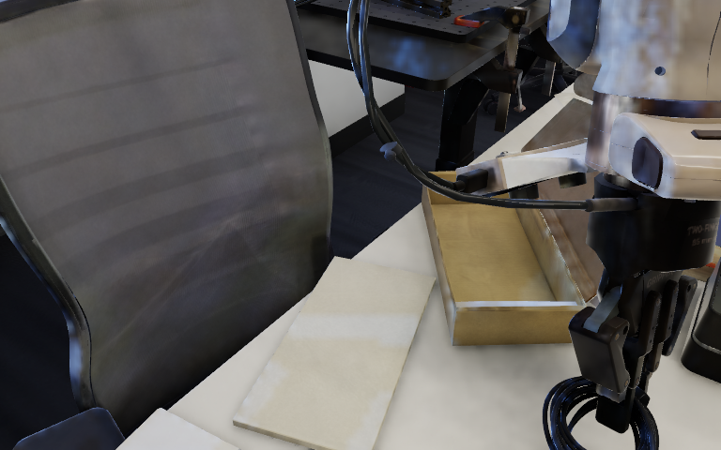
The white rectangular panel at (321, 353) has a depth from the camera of 58 cm.
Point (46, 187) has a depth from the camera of 63 cm.
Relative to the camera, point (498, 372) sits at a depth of 57 cm.
